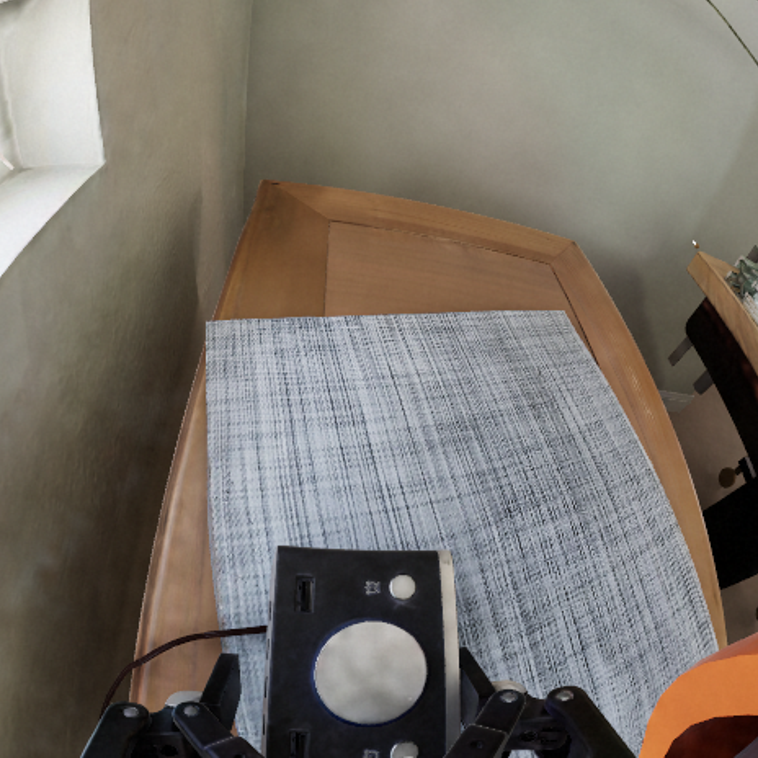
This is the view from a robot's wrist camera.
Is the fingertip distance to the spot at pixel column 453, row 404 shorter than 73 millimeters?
Nope.
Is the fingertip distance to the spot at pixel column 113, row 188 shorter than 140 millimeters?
Nope.
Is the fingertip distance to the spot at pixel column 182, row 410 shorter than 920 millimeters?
Yep.
